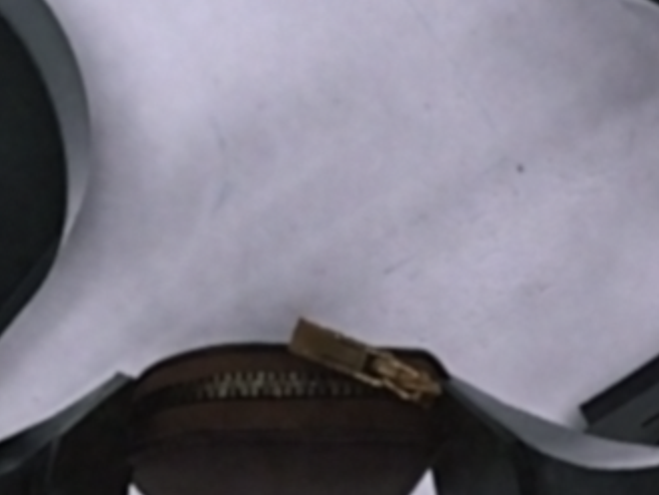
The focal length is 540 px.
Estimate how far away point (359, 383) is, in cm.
12.1
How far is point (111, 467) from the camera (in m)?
0.119
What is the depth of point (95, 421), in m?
0.109
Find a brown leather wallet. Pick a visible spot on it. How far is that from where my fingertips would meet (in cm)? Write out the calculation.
Where the fingertips would meet: pixel (275, 369), depth: about 14.2 cm
Brown leather wallet: pixel (313, 453), depth: about 12.4 cm
Ahead = object depth - fingertip depth = 12.4 - 14.2 = -1.8 cm
Right of the fingertips: about 0.9 cm
Down from the fingertips: about 1.8 cm
Total distance = sqrt(ahead^2 + right^2 + down^2) = sqrt((-1.8)^2 + 0.9^2 + 1.8^2) = 2.7 cm
